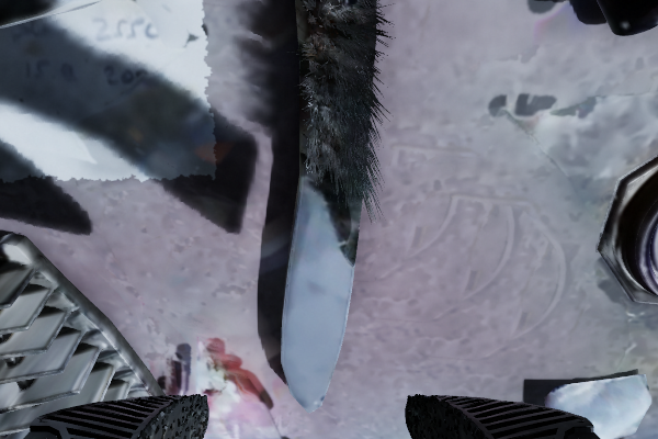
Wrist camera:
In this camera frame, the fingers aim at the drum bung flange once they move up.
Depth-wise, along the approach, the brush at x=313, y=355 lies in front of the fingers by 5.9 cm.
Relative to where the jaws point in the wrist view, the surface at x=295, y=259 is 2.9 cm up.
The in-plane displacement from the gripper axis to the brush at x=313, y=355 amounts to 0.4 cm right and 1.4 cm down.
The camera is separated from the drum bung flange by 22.2 cm.
